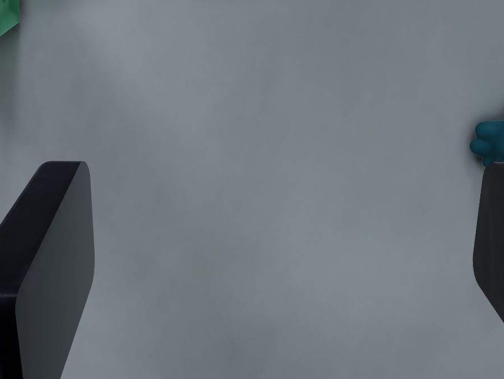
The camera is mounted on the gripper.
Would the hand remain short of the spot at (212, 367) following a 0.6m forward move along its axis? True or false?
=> False
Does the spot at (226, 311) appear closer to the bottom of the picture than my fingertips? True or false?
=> True
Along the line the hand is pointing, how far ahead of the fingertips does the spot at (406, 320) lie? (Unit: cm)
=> 24cm
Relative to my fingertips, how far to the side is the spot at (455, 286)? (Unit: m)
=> Right: 0.13m
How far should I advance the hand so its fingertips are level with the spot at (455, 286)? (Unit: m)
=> 0.24m
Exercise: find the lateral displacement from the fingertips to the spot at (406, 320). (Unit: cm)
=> Right: 11cm
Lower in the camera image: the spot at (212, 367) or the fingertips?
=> The spot at (212, 367)
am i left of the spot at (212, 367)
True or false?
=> False
